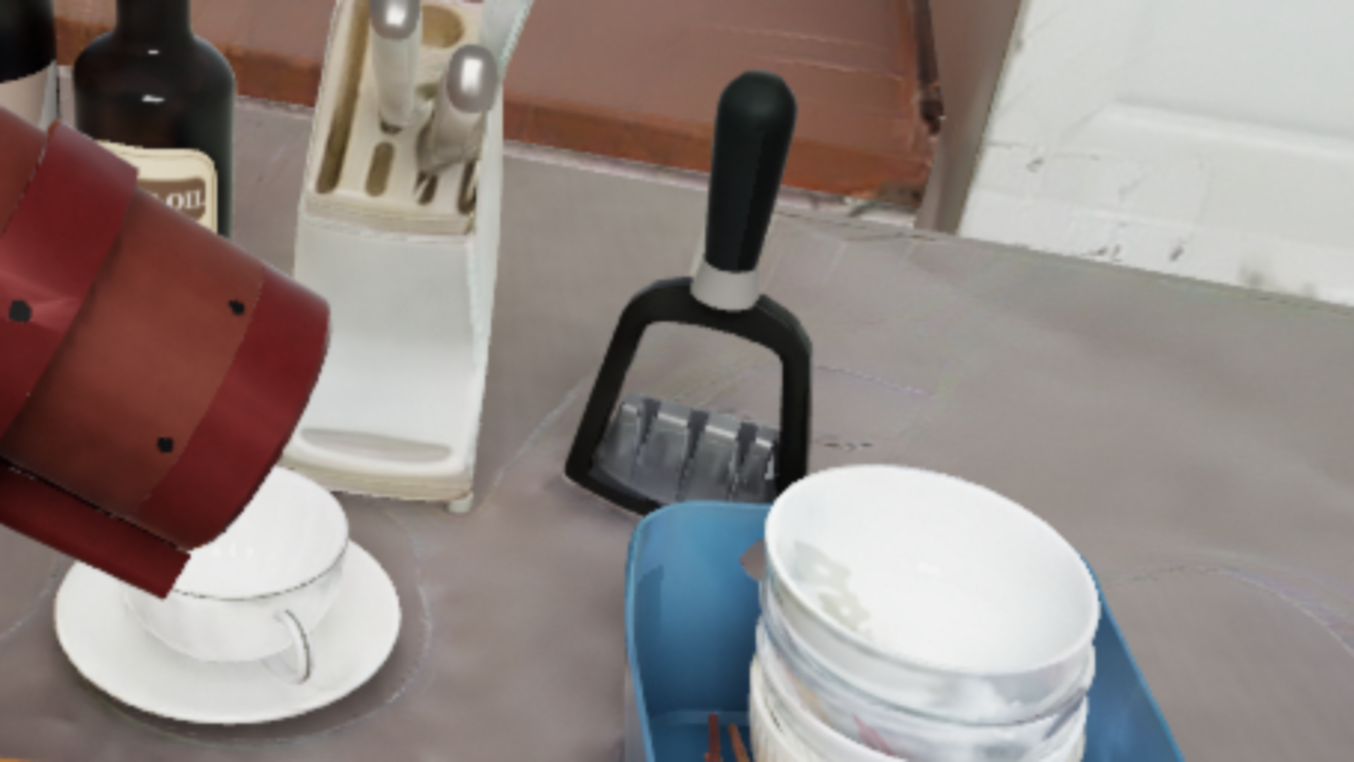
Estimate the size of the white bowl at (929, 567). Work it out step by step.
Actual span ≈ 11.3 cm
Edges: (765, 540), (1088, 648)
Span in the image = √((1088 - 765)² + (648 - 540)²) = 341 px
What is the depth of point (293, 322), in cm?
35.4
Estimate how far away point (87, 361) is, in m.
0.33
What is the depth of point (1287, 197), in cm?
141.8
